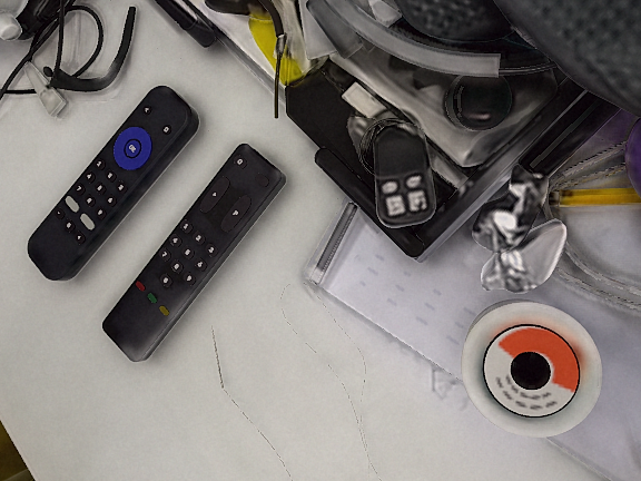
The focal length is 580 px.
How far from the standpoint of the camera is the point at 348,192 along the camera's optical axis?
0.968 feet

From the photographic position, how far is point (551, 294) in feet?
0.93

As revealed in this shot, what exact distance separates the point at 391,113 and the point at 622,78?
0.12 metres

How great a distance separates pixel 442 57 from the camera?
21.6 cm

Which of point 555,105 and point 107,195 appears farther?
point 107,195

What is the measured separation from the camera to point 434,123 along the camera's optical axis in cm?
27.3

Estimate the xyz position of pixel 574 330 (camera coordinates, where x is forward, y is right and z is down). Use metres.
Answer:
(0.182, 0.080, 0.028)

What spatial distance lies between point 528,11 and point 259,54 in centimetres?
17.5

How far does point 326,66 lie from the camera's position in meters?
0.31

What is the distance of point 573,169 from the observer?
0.918ft

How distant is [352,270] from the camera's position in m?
0.32

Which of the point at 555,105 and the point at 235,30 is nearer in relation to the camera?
the point at 555,105

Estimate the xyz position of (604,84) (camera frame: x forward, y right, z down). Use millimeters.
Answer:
(199, 97, -54)

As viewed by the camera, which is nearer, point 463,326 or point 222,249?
point 463,326

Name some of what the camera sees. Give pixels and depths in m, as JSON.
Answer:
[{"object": "black key fob", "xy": [412, 196], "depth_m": 0.267}, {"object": "slim black remote", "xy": [179, 267], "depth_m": 0.331}, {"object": "grey curved band", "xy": [377, 33], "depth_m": 0.224}, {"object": "white roll", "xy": [551, 400], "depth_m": 0.177}]

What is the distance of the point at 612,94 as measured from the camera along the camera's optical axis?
0.20 m

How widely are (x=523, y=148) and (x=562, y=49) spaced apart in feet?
0.23

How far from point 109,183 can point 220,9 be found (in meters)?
0.12
